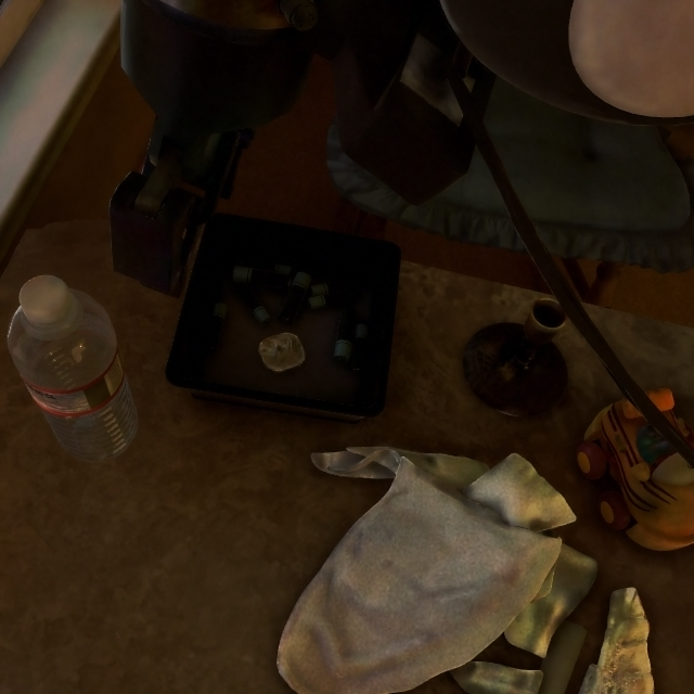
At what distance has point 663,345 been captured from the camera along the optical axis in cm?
71.4

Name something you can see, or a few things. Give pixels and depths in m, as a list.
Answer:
- battery (291,310): 0.664 m
- clear plastic bottle (99,426): 0.540 m
- off-white strip (629,652): 0.556 m
- white crumpled cloth (394,578): 0.537 m
- dark candle holder (518,356): 0.653 m

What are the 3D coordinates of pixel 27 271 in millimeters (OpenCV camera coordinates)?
(-282, -66, 678)

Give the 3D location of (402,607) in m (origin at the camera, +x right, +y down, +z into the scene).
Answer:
(0.038, 0.178, 0.524)

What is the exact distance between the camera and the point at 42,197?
0.96 m

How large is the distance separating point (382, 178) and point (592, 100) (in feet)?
0.34

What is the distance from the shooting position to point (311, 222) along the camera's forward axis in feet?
4.83

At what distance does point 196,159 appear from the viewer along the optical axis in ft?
1.00

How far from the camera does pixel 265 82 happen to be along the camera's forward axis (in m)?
0.28

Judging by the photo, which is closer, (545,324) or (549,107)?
(545,324)

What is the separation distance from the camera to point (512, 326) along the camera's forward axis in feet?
2.28

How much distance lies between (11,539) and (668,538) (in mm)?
492

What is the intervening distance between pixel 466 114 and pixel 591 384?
0.49m

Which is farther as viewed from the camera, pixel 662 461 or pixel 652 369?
pixel 652 369

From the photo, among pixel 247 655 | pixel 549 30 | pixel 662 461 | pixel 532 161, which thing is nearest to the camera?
pixel 549 30

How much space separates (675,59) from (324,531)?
0.49m

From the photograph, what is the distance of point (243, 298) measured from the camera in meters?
0.67

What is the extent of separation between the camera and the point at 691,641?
581 mm
